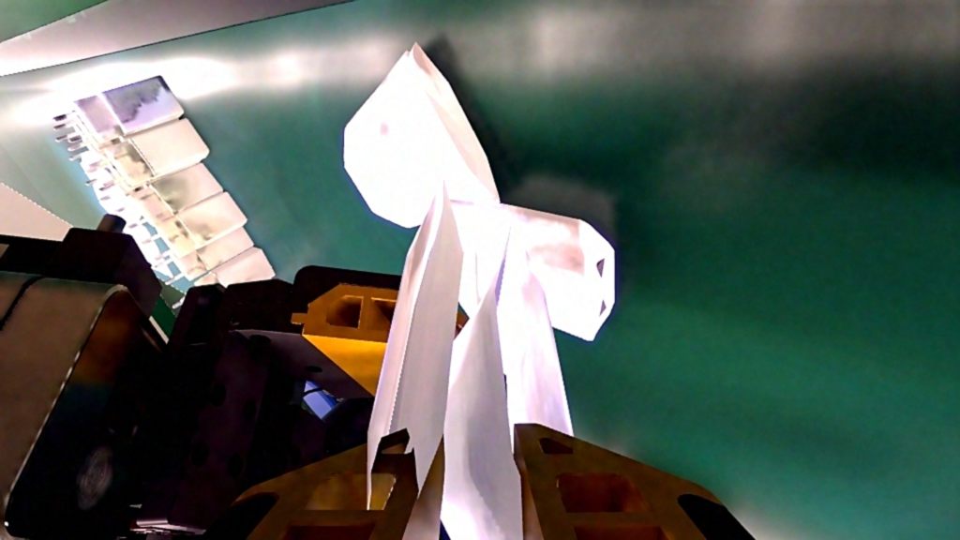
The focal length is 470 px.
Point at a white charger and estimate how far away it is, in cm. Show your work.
Location: (210, 213)
Endpoints: (183, 211), (202, 247)
Size in the image = √((202 − 183)² + (247 − 211)²) = 41 px
Physical size ≈ 3.8 cm
Depth = focal length × physical size ÷ size in the image = 470 × 3.8 ÷ 41 = 43.6 cm
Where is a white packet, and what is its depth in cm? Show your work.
Location: (481, 364)
Endpoints: (448, 534), (516, 225)
Size in the image = √((516 − 448)² + (534 − 225)²) = 316 px
Physical size ≈ 7.4 cm
Depth = focal length × physical size ÷ size in the image = 470 × 7.4 ÷ 316 = 11.0 cm
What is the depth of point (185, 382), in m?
0.134
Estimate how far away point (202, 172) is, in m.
0.482
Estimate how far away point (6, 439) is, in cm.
6.6
